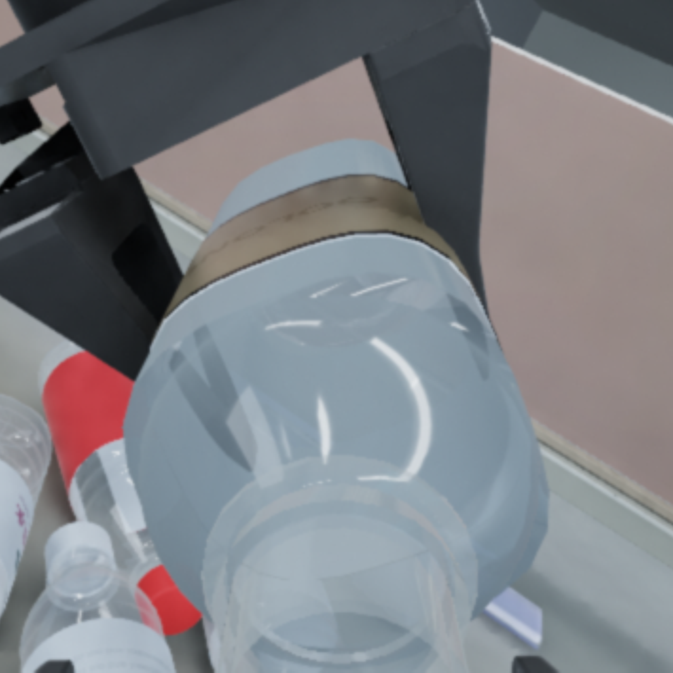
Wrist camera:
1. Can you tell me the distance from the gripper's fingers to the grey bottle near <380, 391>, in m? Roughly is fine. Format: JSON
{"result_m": 0.04}
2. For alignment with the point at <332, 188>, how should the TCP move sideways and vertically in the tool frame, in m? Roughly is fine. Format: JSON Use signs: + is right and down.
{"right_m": 0.01, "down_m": -0.03}
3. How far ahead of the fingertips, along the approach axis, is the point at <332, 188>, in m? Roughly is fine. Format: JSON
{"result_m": 0.11}
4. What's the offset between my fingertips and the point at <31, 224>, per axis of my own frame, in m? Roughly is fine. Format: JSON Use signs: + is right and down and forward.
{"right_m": -0.05, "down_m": -0.03, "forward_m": 0.08}
